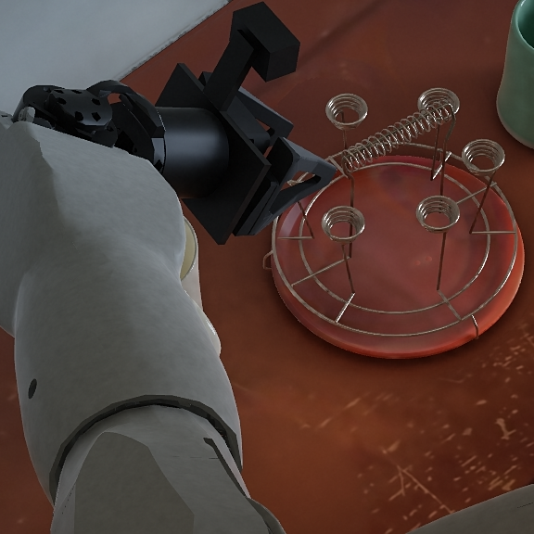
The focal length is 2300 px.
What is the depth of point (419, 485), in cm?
157.2
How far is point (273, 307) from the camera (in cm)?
166.9
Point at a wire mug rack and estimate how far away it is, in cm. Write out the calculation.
Pixel: (402, 273)
Edges: (272, 232), (514, 217)
Size in the image = √((514 - 272)² + (232 - 217)²) = 242 px
Physical size ≈ 17.8 cm
Depth = focal length · physical size / size in the image = 2300 · 17.8 / 242 = 169.2 cm
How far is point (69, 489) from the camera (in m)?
1.042
